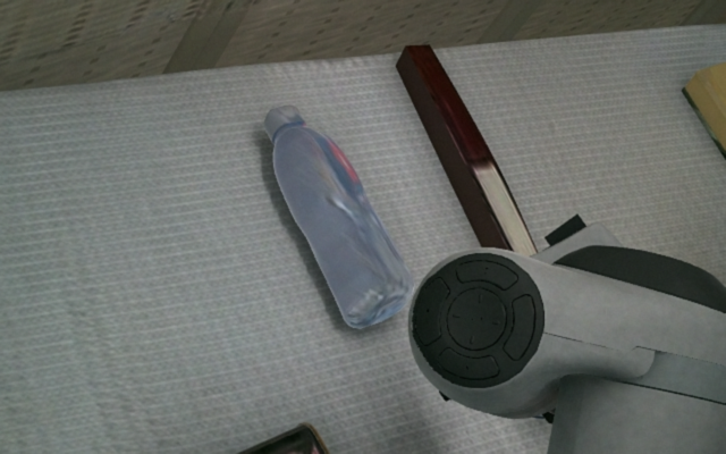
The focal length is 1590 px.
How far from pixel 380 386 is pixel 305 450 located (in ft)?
0.400

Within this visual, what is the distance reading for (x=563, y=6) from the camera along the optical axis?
1.851 m

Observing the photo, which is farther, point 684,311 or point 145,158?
point 145,158

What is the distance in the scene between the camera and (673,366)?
2.660 feet

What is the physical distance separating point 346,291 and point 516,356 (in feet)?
1.319

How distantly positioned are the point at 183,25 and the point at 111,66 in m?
0.071

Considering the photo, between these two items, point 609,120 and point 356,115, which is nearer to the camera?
point 356,115

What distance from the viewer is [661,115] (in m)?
1.491

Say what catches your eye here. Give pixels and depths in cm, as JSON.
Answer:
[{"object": "long dark red box", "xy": [453, 146], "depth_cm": 132.0}, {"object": "translucent plastic bottle", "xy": [306, 171], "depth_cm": 120.8}]

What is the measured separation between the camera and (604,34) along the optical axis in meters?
1.517

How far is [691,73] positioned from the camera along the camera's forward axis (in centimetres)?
154.2

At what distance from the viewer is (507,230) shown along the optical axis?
128.8 centimetres

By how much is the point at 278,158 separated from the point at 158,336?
0.586ft

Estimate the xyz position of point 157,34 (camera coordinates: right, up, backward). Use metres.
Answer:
(-0.173, 0.162, -1.344)

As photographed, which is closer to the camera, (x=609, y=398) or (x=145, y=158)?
(x=609, y=398)

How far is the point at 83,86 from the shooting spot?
1223 millimetres

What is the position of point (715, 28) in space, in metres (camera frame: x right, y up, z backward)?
(0.352, 0.198, -1.594)

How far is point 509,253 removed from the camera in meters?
0.813
